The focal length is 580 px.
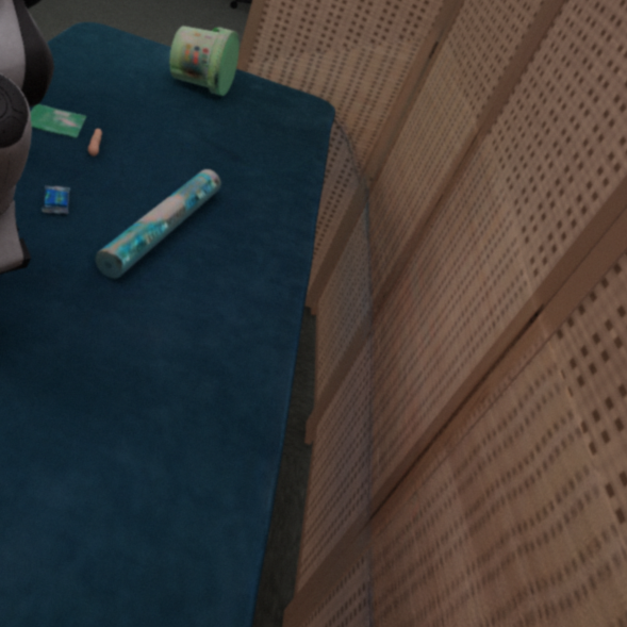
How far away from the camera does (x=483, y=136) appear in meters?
0.999

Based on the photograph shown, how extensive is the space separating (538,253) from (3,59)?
630 millimetres

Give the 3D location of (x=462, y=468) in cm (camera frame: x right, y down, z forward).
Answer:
(18.2, 18.6, 77.6)

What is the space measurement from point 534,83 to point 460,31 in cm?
49.0

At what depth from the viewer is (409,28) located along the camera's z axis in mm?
1377

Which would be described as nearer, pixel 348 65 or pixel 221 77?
pixel 221 77

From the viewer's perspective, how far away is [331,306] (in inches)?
69.62

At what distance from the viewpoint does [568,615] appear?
56.2 cm

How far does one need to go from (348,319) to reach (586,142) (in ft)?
3.006

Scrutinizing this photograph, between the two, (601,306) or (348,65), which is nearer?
(601,306)

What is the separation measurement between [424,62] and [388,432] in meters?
0.928

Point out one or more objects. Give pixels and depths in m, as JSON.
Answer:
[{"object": "green flat packet", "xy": [55, 118], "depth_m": 1.017}, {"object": "light green bucket", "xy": [183, 61], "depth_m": 1.223}]

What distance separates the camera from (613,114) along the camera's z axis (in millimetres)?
650

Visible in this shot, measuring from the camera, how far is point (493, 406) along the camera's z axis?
29.11 inches

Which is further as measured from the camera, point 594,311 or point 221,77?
point 221,77

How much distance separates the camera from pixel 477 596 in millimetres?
692

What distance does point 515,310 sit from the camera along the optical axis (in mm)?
742

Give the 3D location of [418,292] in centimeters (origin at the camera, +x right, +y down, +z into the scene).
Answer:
(19.2, -4.7, 110.6)
